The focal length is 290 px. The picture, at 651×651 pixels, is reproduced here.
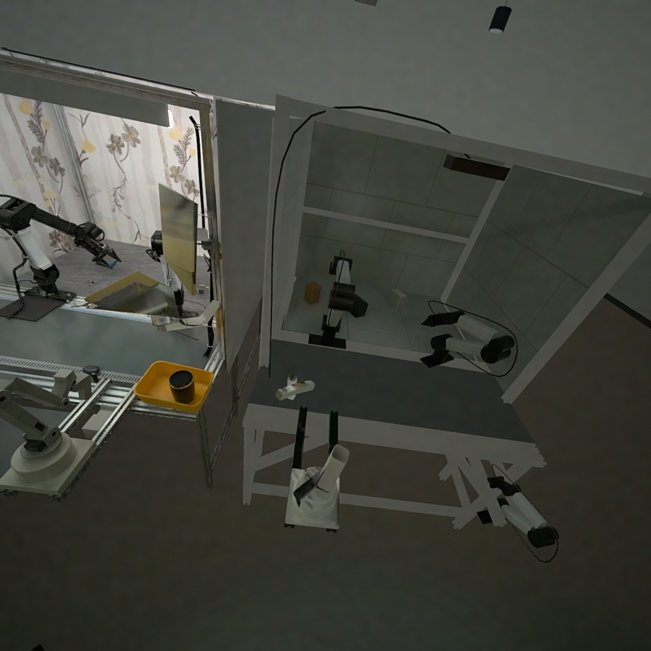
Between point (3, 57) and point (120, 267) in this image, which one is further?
point (120, 267)

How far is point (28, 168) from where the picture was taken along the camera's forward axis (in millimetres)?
1529

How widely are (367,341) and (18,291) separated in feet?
5.62

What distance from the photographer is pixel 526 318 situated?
137.7 cm

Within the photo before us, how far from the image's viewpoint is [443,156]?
1.68 meters

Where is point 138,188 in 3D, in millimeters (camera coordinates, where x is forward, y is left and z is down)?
(1876, 1226, -895)

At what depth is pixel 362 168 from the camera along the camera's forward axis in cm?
173.2

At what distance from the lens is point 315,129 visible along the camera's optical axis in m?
1.63

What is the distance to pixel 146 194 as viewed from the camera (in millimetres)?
1893

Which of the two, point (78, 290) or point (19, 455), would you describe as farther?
point (78, 290)

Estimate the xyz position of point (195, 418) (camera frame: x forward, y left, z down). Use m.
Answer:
(1.039, 0.472, 0.337)

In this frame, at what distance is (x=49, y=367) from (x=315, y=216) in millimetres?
1556

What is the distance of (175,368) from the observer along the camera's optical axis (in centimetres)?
112.5

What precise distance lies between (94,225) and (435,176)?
193.7 cm

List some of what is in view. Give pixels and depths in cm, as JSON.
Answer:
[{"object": "yellow tub", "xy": [158, 371], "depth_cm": 112.5}, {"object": "black cylinder", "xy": [182, 394], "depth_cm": 101.7}]

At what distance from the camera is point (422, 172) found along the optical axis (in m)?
1.73

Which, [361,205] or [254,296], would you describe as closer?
[254,296]

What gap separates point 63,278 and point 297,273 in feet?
4.42
